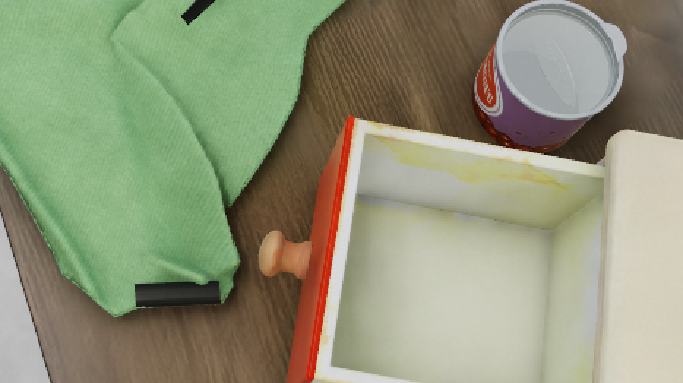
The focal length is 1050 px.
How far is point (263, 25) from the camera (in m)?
0.56
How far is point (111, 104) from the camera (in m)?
0.53
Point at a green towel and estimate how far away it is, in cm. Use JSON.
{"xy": [82, 34], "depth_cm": 54.0}
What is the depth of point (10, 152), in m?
0.52
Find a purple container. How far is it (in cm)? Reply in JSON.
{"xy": [515, 123], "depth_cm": 53.7}
